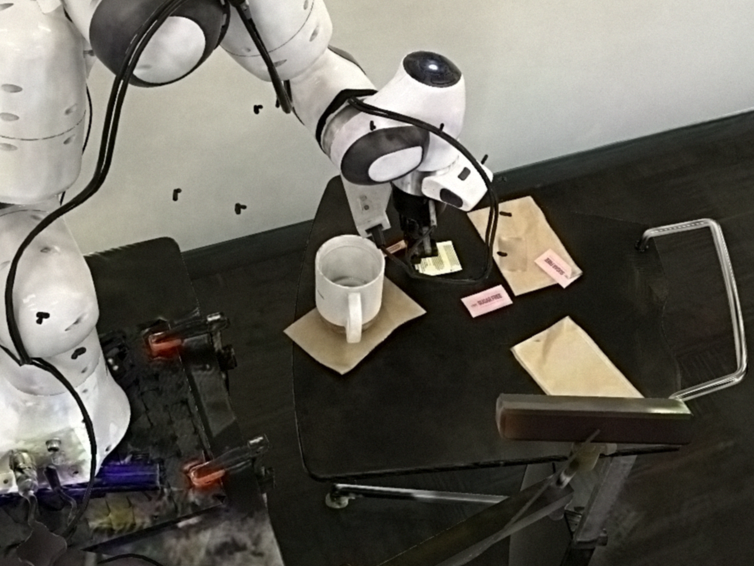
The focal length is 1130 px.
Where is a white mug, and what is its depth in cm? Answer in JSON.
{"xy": [350, 314], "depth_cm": 139.9}
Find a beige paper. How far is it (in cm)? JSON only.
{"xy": [524, 237], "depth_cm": 164.3}
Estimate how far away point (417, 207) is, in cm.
144.0
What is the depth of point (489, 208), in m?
1.67
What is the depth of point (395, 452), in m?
1.40
